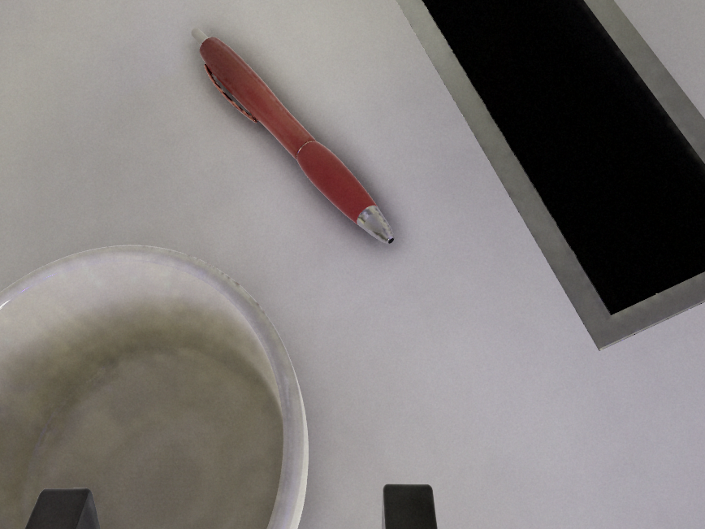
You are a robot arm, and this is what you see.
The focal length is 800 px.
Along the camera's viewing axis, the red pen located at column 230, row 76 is 327mm out.
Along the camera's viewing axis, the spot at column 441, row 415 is 263mm out.
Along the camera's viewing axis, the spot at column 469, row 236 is 286mm out.
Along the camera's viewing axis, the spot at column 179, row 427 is 277mm out.
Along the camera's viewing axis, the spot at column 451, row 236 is 288mm out.
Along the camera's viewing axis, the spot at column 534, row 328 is 267mm out.
